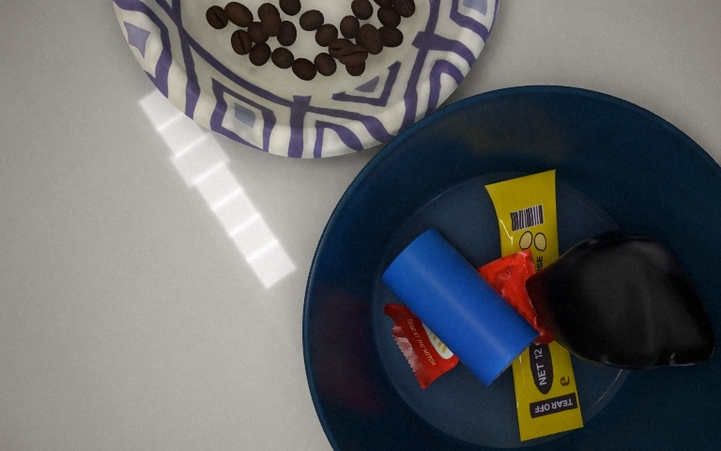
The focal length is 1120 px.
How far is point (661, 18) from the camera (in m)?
0.474
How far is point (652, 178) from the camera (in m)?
0.435
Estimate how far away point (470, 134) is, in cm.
42.7
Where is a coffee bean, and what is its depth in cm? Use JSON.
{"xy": [389, 37], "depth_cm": 45.6}
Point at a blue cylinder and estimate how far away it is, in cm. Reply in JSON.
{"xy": [449, 297], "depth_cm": 42.9}
